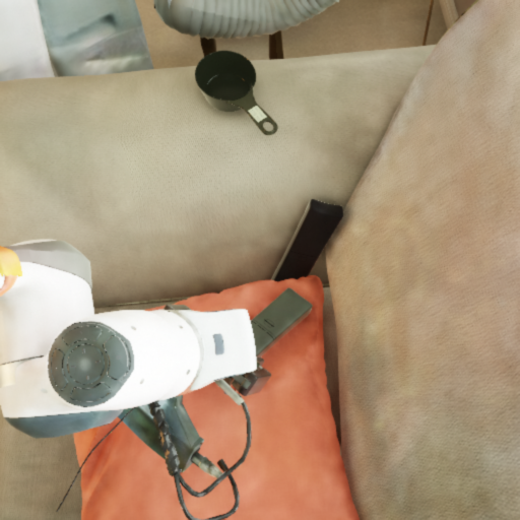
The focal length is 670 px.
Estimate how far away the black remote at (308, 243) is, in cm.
103.7
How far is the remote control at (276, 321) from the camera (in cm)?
93.4
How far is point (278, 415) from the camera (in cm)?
83.4
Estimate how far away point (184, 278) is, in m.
1.077
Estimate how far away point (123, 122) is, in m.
0.959
